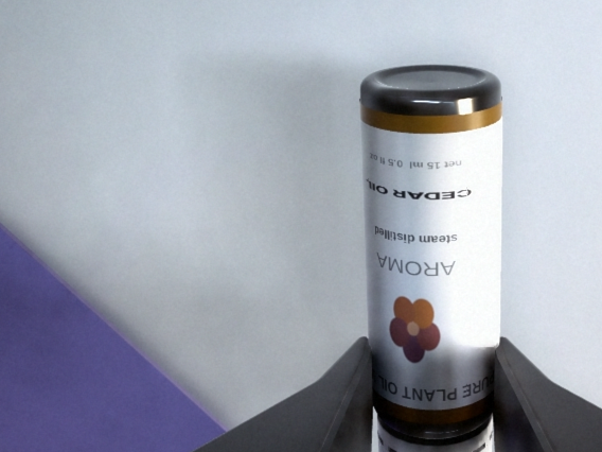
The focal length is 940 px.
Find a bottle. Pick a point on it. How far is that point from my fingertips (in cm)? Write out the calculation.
Where the fingertips would meet: pixel (435, 369), depth ≈ 17.4 cm
Bottle: pixel (409, 301), depth ≈ 15.6 cm
Forward = object depth − fingertip depth = 15.6 − 17.4 = -1.8 cm
Right of the fingertips ≈ -0.5 cm
Down from the fingertips ≈ -1.5 cm
Distance = √(forward² + right² + down²) = √((-1.8)² + (-0.5)² + (-1.5)²) = 2.4 cm
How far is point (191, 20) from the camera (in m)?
0.194
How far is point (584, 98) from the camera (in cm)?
19.8
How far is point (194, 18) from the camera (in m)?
0.194
